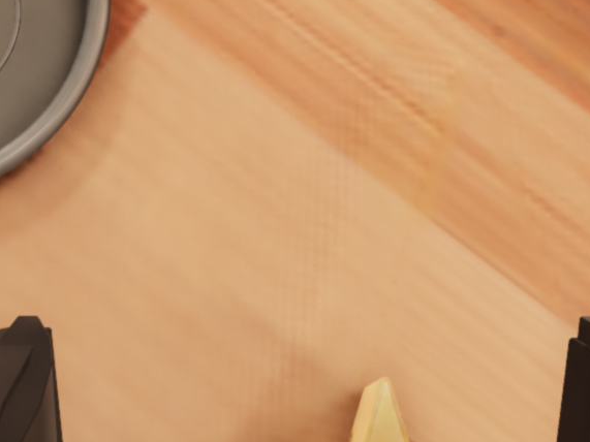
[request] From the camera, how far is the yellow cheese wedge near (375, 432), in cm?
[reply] 13.1
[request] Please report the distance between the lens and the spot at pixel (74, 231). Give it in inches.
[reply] 6.7
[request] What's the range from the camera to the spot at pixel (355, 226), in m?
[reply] 0.171
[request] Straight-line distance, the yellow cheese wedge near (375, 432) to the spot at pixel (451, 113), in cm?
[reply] 6.3
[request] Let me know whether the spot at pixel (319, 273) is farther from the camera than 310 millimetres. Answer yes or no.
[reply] No
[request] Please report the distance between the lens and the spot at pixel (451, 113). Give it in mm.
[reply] 174
